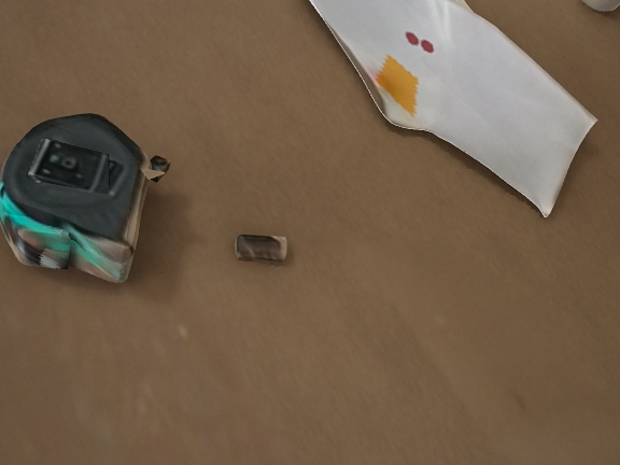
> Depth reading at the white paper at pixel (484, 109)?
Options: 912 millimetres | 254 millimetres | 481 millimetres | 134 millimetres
481 millimetres
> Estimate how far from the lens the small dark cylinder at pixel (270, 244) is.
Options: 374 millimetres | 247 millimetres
374 millimetres
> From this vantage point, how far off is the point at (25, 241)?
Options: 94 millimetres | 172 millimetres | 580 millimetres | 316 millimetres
316 millimetres
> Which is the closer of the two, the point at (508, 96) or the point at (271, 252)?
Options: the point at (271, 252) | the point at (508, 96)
the point at (271, 252)
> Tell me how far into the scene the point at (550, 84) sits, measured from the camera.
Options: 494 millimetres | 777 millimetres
494 millimetres
